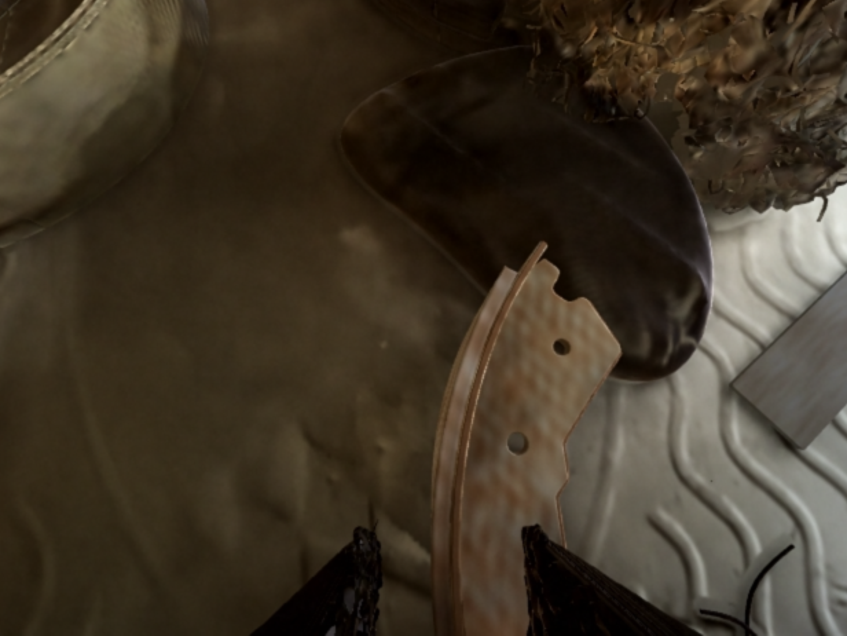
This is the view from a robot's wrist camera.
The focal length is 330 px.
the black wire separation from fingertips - 10 cm
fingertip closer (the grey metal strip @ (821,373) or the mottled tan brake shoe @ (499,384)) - the mottled tan brake shoe
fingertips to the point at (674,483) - 8 cm
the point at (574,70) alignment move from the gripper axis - right 5 cm, up 13 cm
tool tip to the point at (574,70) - 15 cm
